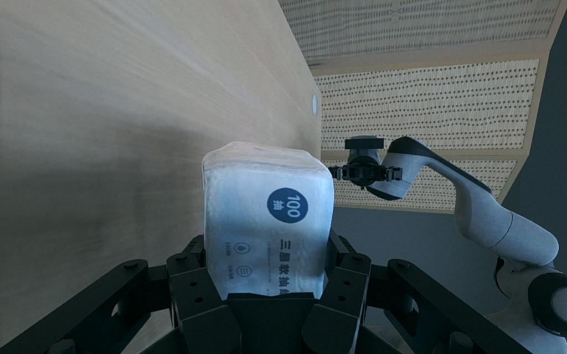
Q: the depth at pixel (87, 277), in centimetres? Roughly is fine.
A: That's 16cm.
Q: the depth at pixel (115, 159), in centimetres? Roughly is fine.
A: That's 18cm.
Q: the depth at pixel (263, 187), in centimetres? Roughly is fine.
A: That's 11cm.
